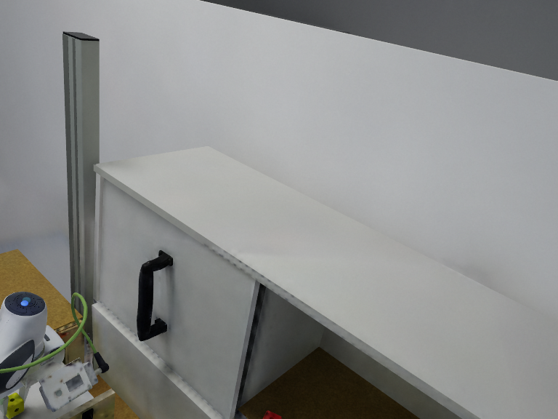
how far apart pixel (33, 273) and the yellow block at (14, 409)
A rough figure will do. about 43 centimeters
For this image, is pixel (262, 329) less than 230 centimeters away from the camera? yes
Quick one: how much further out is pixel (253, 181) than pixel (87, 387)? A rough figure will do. about 20 centimeters
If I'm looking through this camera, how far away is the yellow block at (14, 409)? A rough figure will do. about 102 centimeters
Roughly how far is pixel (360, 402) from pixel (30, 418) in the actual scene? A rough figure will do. about 75 centimeters
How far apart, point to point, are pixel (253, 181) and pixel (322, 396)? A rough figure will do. about 54 centimeters
